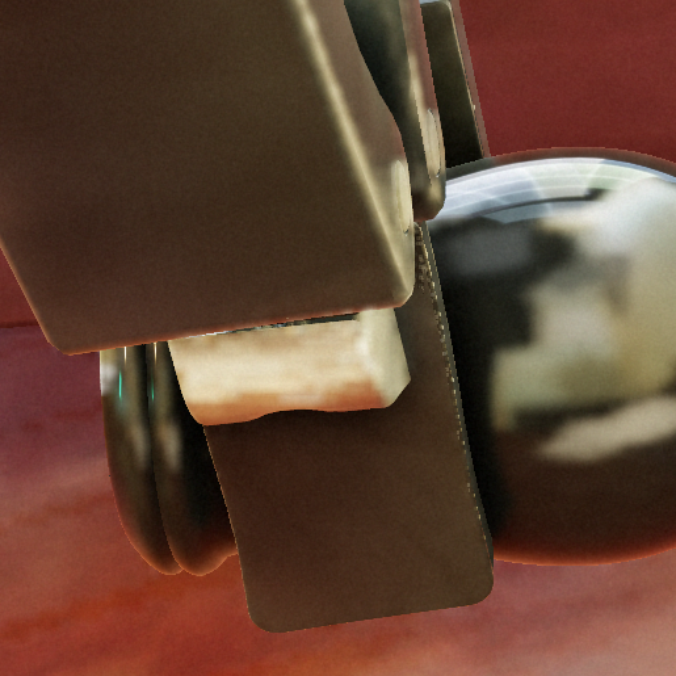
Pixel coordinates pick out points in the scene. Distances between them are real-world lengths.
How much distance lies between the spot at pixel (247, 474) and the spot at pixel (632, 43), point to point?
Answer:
131 mm
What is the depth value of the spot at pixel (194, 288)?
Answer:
256 mm or so.
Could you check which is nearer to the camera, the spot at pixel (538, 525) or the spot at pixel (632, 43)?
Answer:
Should be the spot at pixel (538, 525).
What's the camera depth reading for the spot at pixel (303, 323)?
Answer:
It's 276 mm away.
